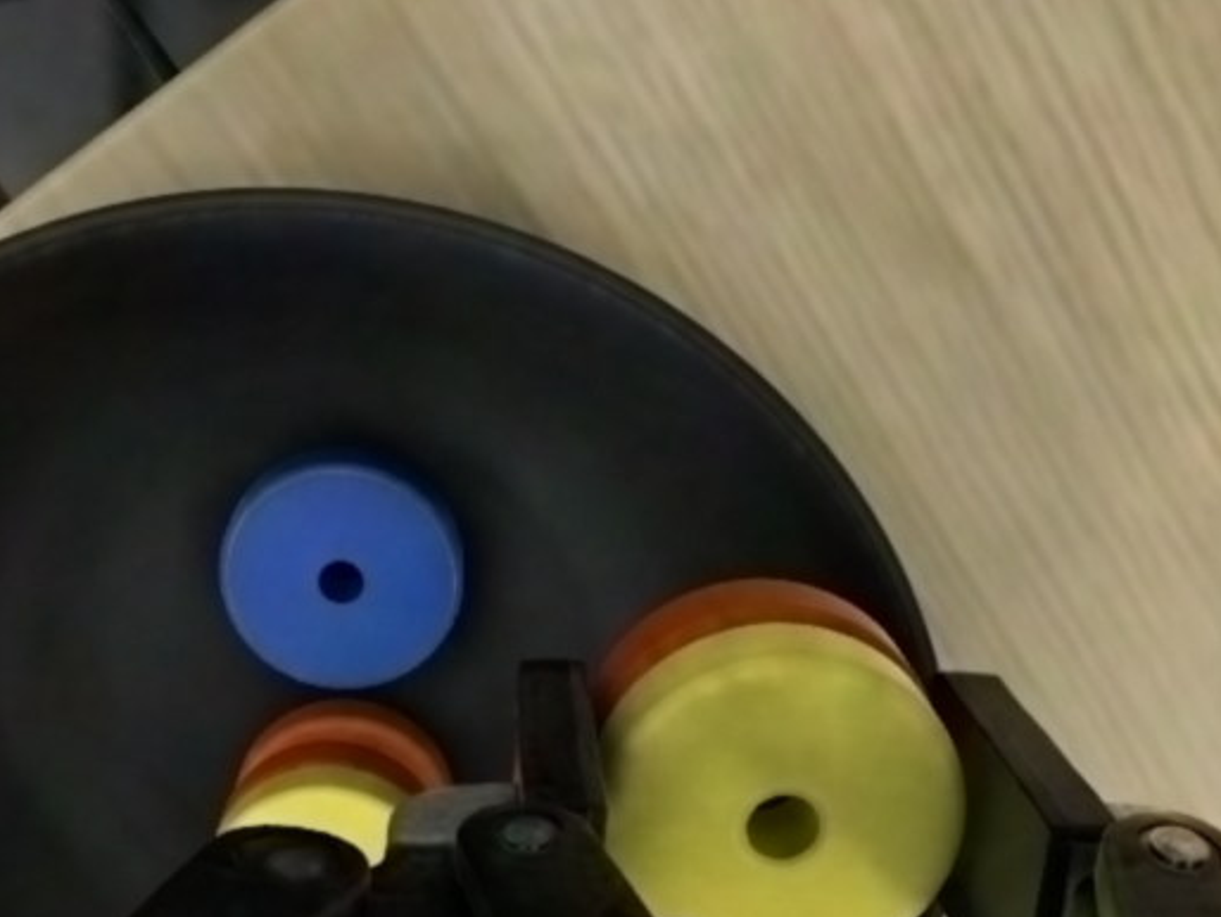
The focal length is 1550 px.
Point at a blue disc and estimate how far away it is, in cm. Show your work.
Position in the image: (357, 485)
Opposite edges: (219, 567), (462, 567)
Size in pixels = 462 - 219 = 243 px
True size ≈ 3.8 cm
Distance = focal length × true size / size in pixels = 1550 × 3.8 / 243 = 24.2 cm
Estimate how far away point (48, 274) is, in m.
0.189
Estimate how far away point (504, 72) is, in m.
0.227
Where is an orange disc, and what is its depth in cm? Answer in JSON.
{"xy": [362, 730], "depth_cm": 25.0}
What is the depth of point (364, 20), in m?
0.224
